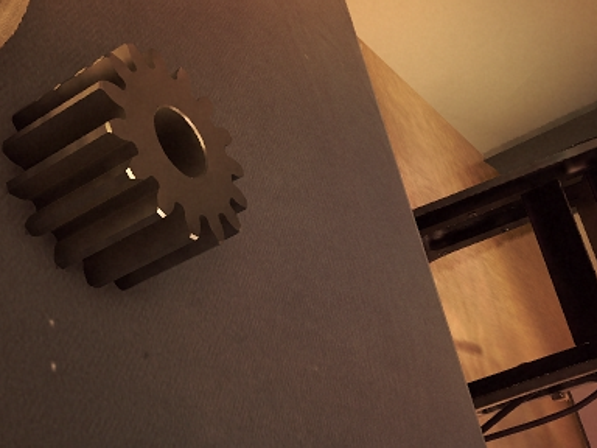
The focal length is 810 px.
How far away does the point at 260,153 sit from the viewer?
24.7 cm

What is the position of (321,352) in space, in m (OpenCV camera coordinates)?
(0.006, 0.036, 0.228)

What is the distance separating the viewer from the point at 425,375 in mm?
290

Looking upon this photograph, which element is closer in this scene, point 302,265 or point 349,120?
point 302,265

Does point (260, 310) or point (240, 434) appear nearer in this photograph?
point (240, 434)

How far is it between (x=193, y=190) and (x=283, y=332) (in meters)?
0.072

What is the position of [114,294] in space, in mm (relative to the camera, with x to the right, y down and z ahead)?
(-37, 14, 162)

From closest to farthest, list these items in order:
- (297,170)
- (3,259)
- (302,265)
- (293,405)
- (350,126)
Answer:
(3,259) → (293,405) → (302,265) → (297,170) → (350,126)

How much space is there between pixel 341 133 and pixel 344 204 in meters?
0.041

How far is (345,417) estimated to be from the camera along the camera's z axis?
22.5cm

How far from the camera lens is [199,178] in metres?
0.157

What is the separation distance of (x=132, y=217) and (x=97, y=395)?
3.3 cm

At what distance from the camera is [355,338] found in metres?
0.251

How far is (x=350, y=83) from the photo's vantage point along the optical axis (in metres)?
0.356

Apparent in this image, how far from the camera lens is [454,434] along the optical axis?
0.955 ft

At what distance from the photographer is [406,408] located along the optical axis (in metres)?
0.263

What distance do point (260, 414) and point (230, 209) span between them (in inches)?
2.14
